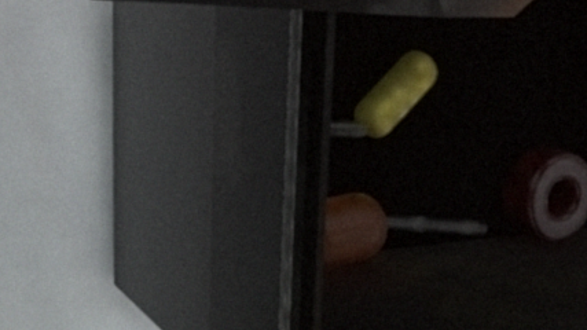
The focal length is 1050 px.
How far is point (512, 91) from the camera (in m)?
0.45
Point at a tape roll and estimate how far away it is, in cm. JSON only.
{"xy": [536, 194], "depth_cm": 44.4}
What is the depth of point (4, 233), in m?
0.35
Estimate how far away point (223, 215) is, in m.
0.26
